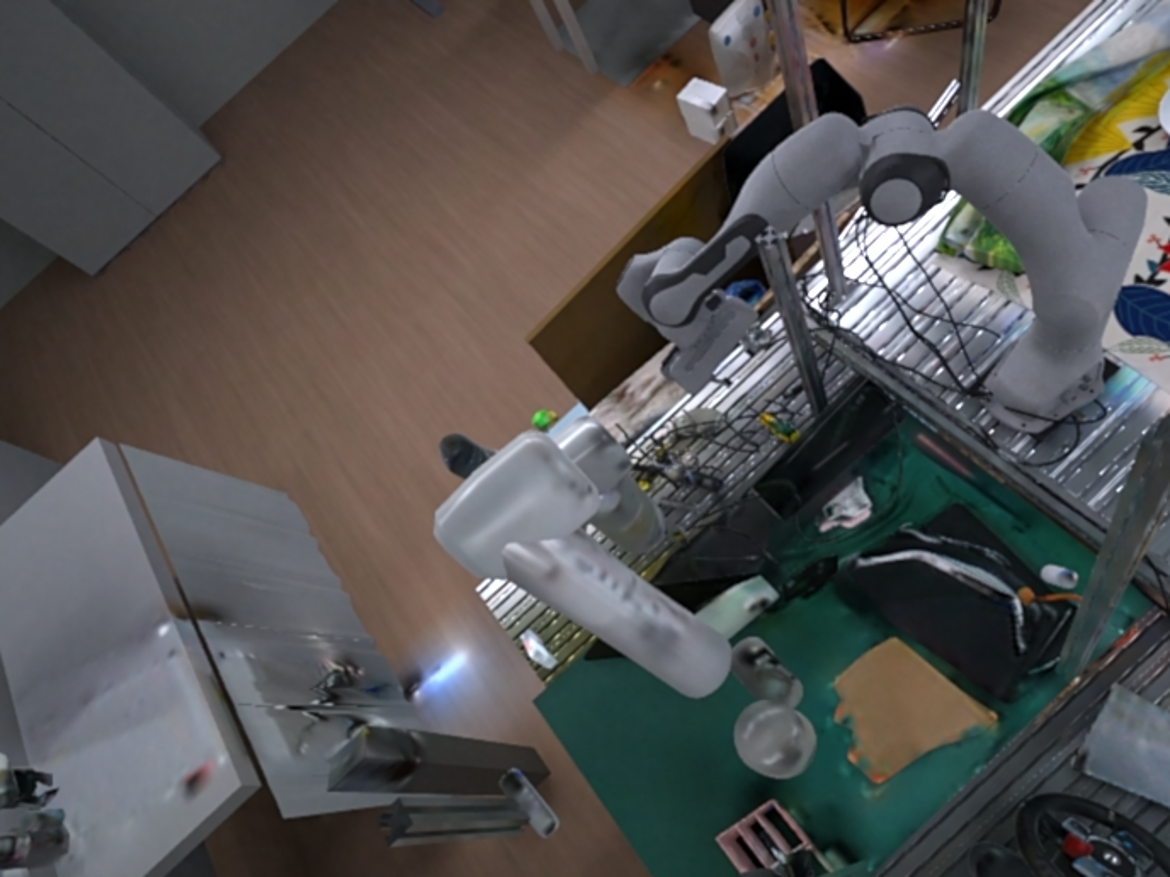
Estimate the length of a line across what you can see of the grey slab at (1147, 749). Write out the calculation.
Physical size ≈ 14.1 cm
Opposite edges: (1127, 791), (1166, 712)
Apparent size = √((1166 − 1127)² + (791 − 712)²) = 88 px
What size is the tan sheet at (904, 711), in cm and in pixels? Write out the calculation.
Physical size ≈ 22.2 cm
Opposite edges: (853, 763), (942, 674)
Apparent size = √((942 − 853)² + (763 − 674)²) = 126 px
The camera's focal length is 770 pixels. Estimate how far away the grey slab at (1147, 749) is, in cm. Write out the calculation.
Distance = focal length × physical size / apparent size = 770 × 14.1 / 88 = 123.4 cm
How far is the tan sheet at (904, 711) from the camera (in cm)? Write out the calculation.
Distance = focal length × physical size / apparent size = 770 × 22.2 / 126 = 135.7 cm
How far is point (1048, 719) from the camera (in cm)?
130.7
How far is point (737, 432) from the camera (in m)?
1.66
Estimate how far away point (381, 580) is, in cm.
271.4
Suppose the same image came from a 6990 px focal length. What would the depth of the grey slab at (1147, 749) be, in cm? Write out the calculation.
Distance = focal length × physical size / apparent size = 6990 × 14.1 / 88 = 1120.0 cm
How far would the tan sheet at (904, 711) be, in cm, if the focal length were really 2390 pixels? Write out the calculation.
Distance = focal length × physical size / apparent size = 2390 × 22.2 / 126 = 421.1 cm
